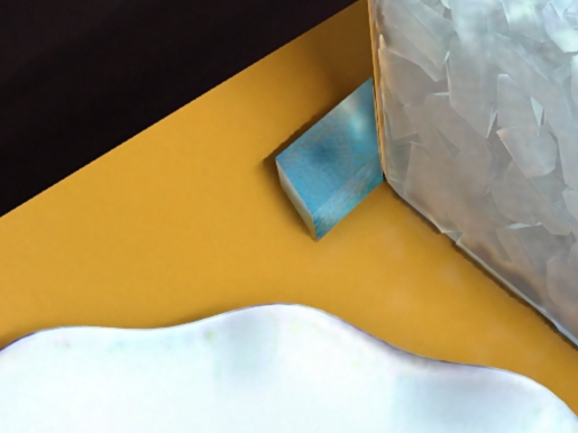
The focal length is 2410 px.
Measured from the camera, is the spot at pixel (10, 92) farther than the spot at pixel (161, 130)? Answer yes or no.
Yes
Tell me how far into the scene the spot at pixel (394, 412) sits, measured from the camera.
0.46 m
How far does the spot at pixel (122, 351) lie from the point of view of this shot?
0.46 m
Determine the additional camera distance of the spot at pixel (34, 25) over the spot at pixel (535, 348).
0.52 m
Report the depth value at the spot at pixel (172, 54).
1.09 m
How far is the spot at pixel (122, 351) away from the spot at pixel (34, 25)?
0.56 m
